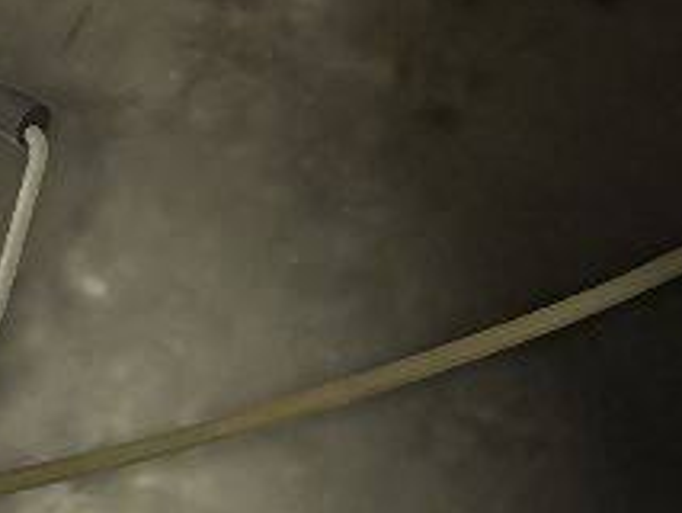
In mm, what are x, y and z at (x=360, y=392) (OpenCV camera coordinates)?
(7, 64, 530)

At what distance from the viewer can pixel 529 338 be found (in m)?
0.55

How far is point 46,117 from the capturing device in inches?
20.33

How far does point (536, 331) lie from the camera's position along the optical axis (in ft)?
1.79

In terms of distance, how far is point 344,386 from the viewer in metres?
0.53

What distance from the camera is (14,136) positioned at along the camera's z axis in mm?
505

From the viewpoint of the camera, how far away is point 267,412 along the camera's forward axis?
52.3 cm

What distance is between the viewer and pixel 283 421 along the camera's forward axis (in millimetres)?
527

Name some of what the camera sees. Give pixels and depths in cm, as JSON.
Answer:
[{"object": "yellow air hose", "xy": [363, 389], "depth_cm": 53.0}]

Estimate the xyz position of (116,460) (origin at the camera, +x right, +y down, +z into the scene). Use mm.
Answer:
(-105, 94, 512)

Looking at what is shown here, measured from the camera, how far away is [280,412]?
0.52 m
